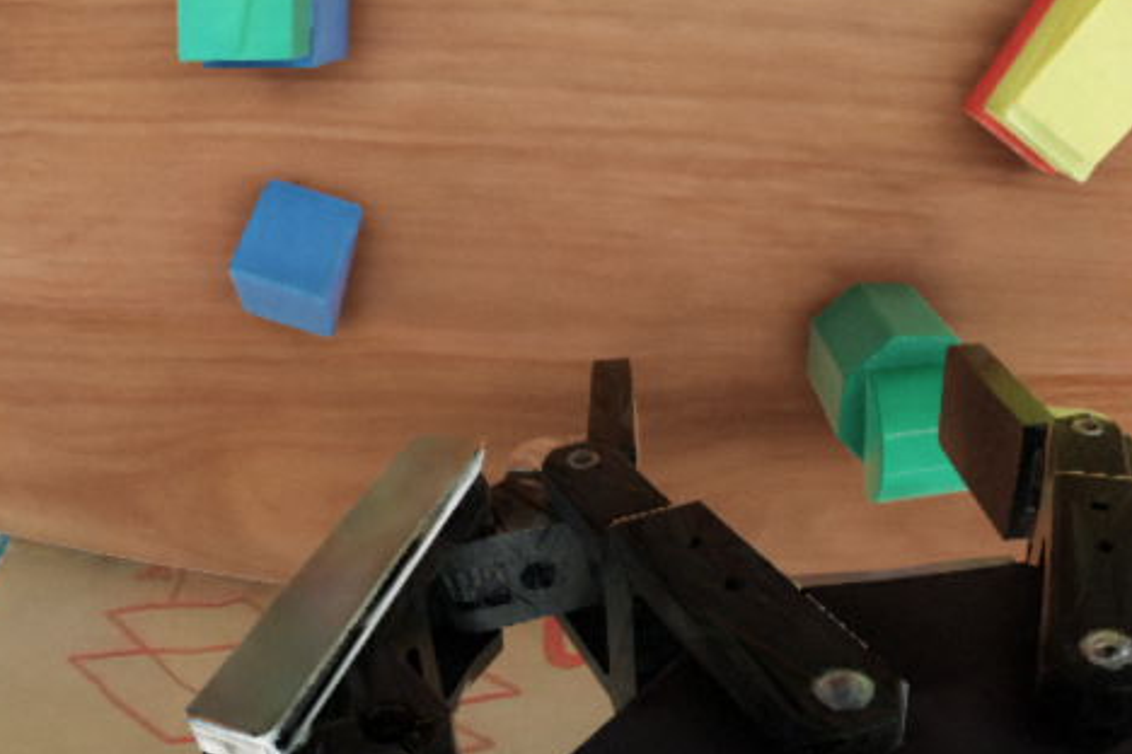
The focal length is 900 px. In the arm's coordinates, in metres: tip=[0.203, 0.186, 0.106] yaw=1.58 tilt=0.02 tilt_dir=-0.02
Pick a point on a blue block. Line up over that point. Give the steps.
Blue block: at (286, 262)
Where the gripper would land: (738, 269)
Error right in the picture ≈ -0.119 m
Error up in the picture ≈ 0.011 m
Picture right, in the arm's axes = (cos(yaw), sin(yaw)) = (cos(1.58), sin(1.58)) = (-0.009, 1.000)
Picture up, in the arm's axes = (-sin(yaw), cos(yaw)) = (-1.000, -0.009)
Move = error right * picture right + error up * picture up = -0.119 * (-0.009, 1.000) + 0.011 * (-1.000, -0.009) = (-0.010, -0.119) m
Target = tip + move = (0.203, 0.186) + (-0.010, -0.119) = (0.193, 0.067) m
Length of the move = sqrt((-0.010)^2 + (-0.119)^2) = 0.119 m
Already lined up (within 0.02 m)? 0.119 >= 0.02, so no
